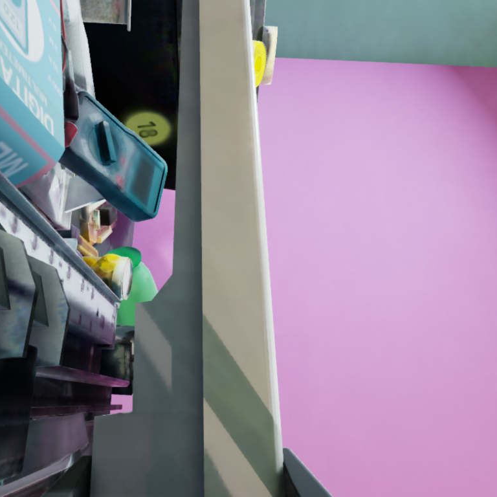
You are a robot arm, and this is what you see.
The approach depth from the fingertips to the teal multimeter at column 103, row 138 is about 32 centimetres.
In this image, the teal multimeter at column 103, row 138 sits on the gripper's left.
In the wrist camera frame, the gripper points at the teal multimeter at column 103, row 138 by going up.
